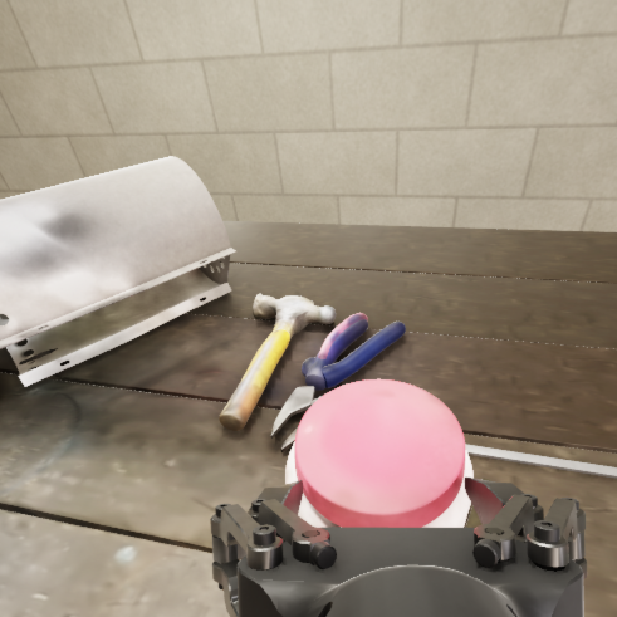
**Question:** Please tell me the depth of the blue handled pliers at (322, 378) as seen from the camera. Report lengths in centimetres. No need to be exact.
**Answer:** Roughly 42 centimetres.

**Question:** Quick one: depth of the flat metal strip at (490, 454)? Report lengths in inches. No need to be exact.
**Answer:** Roughly 13 inches.

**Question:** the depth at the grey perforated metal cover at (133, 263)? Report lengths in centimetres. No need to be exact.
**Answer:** Roughly 48 centimetres.

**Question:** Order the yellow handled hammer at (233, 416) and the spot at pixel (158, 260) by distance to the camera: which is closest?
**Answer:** The yellow handled hammer at (233, 416).

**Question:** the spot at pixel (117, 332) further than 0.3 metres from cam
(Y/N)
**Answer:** Y.

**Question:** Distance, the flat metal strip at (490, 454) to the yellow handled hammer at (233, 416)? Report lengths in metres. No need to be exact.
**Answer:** Roughly 0.23 metres.

